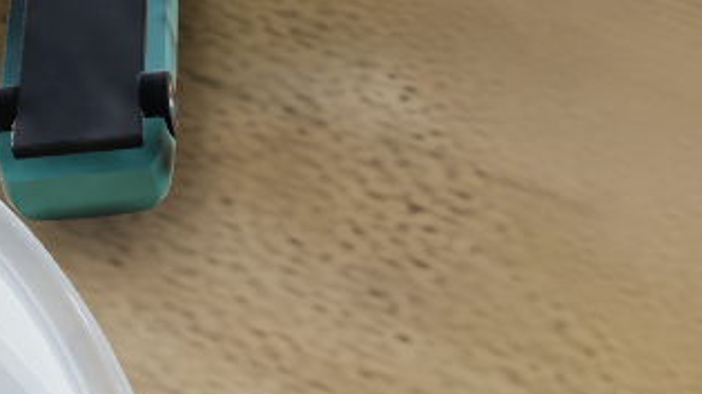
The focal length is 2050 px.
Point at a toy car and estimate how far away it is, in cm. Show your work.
Position in the image: (117, 10)
Endpoints: (4, 52), (176, 54)
Size in the image = √((176 − 4)² + (54 − 52)²) = 172 px
True size ≈ 2.7 cm
Distance from the camera = focal length × true size / size in the image = 2050 × 2.7 / 172 = 32.2 cm
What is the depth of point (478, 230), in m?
0.31
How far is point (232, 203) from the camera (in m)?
0.32
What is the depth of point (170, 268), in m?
0.31
